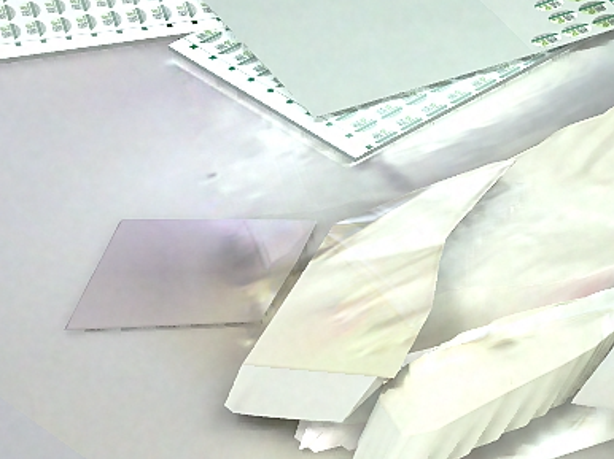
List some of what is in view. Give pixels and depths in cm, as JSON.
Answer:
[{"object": "folded off-white sheet", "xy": [349, 278], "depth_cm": 336.4}, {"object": "folded bag", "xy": [482, 375], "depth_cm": 325.8}, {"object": "sticker sheets", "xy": [371, 134], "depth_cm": 357.1}, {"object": "thin square sheet", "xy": [201, 272], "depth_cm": 342.9}]

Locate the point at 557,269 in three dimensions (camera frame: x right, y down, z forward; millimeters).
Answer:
(176, 28, 3424)

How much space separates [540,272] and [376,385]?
21.4 centimetres

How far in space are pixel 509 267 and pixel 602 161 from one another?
0.526 ft

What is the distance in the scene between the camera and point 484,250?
11.271 feet

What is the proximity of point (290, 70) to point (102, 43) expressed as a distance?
0.485 ft

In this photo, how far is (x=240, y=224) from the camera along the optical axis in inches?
136.92

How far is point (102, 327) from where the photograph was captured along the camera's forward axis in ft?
11.087

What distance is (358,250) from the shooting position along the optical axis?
3398 millimetres

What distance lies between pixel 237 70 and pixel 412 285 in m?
0.358

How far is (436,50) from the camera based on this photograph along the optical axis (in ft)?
11.997

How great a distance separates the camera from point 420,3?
12.172 ft

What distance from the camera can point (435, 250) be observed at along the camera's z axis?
11.104 ft

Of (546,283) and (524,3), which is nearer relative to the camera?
(546,283)

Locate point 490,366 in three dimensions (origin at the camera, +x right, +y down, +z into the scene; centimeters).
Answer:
(12.3, 9.2, 326.7)

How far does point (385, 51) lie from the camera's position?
143.91 inches

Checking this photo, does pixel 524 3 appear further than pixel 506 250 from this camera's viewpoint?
Yes
